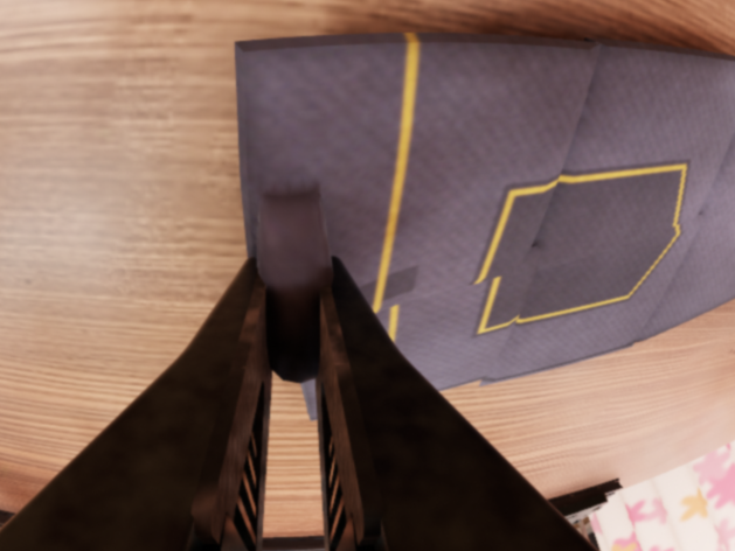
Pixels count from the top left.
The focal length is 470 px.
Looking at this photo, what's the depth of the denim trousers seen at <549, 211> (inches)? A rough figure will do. The denim trousers seen at <549, 211> sits about 5 in away.
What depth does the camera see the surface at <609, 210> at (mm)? Approximately 132 mm.
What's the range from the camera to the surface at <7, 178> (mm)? Maybe 100 mm.
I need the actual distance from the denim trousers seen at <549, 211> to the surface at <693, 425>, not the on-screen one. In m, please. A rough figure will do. 0.41 m or so.
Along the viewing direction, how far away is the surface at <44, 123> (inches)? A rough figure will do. 4 in, roughly.
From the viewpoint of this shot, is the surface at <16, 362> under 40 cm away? yes
